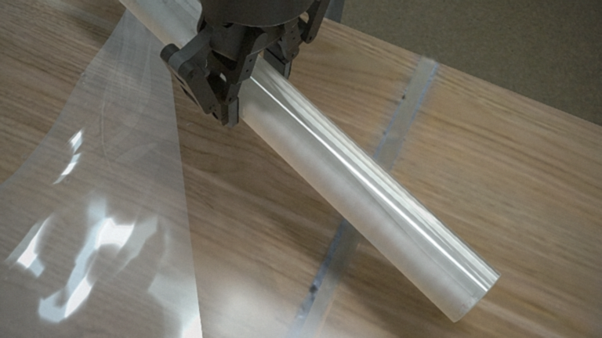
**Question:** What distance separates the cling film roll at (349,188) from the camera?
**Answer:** Approximately 39.3 centimetres

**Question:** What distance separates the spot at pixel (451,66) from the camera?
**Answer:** Approximately 172.6 centimetres

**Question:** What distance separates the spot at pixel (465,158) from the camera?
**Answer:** Approximately 52.5 centimetres

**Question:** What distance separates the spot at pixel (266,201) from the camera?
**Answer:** Approximately 48.8 centimetres

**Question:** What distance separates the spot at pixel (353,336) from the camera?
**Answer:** Approximately 43.8 centimetres

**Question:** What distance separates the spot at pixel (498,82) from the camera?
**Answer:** Approximately 170.8 centimetres

